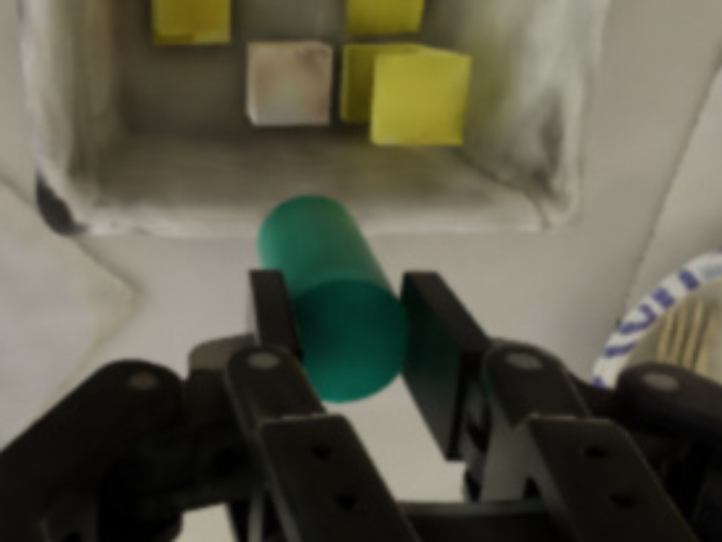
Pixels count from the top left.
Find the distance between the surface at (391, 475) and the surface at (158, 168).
21.0 centimetres
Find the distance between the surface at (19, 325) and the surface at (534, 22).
24.0 centimetres
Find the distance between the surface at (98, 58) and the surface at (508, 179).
15.1 centimetres
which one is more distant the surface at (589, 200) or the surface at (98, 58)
the surface at (589, 200)
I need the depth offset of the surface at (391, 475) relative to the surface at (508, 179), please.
12.1 centimetres
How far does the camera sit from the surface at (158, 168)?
27.5 centimetres
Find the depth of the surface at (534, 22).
27.5 centimetres
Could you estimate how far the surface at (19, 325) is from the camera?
33.2 centimetres
